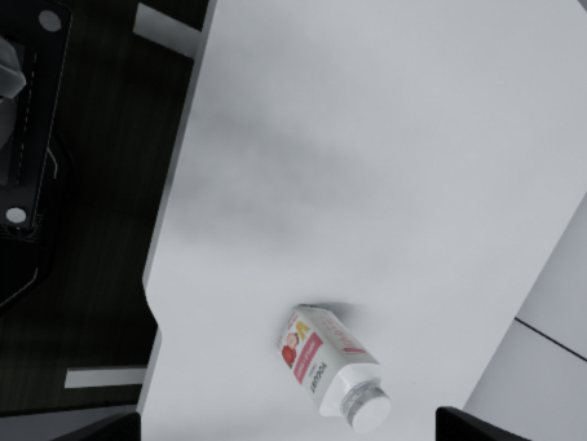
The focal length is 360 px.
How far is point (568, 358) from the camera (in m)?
0.559
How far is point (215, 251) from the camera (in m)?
0.309
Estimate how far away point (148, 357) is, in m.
1.180
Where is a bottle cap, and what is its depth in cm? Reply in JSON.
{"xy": [362, 413], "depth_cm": 28.9}
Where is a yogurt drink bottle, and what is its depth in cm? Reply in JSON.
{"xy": [351, 369], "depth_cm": 30.3}
